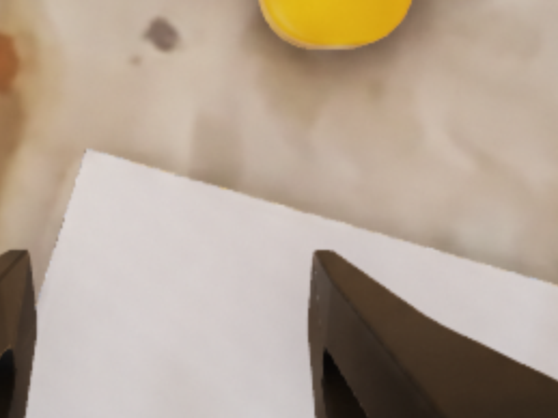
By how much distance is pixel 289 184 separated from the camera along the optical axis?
16.5 centimetres

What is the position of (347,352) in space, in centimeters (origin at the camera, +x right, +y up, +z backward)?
(0.7, -1.6, -9.6)

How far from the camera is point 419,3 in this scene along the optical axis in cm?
16.3

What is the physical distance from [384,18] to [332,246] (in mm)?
44

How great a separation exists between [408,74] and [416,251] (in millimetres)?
33

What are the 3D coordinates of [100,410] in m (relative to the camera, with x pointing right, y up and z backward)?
(-0.034, -0.039, -0.165)

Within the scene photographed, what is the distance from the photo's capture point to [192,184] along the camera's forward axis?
16.1 cm

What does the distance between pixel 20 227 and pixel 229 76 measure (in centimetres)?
4.9

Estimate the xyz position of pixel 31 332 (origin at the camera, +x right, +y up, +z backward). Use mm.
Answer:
(-35, -17, -120)

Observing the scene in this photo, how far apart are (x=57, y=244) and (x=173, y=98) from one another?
3.5cm

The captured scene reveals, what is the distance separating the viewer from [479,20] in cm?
16.4

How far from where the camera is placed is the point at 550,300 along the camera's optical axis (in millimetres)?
170

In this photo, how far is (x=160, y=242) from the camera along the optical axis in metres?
0.162

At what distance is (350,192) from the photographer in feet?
0.546

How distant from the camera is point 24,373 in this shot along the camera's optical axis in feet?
0.377

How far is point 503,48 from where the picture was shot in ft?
0.543
